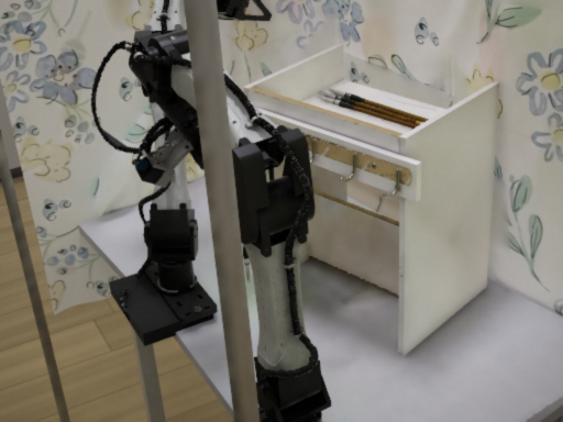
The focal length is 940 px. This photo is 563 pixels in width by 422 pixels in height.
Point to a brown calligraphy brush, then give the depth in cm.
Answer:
[365, 101], 156.6 cm

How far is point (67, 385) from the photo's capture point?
103.47 inches

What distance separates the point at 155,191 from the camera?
5.272 feet

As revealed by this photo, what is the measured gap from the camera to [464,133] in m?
1.417

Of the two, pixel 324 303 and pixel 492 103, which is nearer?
pixel 492 103

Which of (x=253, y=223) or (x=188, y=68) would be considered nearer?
(x=253, y=223)

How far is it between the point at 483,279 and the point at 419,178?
1.279 ft

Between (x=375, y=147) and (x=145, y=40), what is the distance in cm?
35.7

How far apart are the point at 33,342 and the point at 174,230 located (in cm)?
138.4

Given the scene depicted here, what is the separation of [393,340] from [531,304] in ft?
0.833

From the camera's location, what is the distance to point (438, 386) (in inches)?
56.32

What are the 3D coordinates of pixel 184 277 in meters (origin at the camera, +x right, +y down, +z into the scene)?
(-0.169, 0.115, 1.624)

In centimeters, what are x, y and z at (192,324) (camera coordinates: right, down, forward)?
(-15.1, 19.5, 160.2)

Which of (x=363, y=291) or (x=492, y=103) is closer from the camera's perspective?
(x=492, y=103)

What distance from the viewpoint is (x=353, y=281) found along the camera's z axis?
1.685 m

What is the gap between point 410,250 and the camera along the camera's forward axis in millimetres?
1406

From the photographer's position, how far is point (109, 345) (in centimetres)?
277.1

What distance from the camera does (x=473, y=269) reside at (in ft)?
5.195
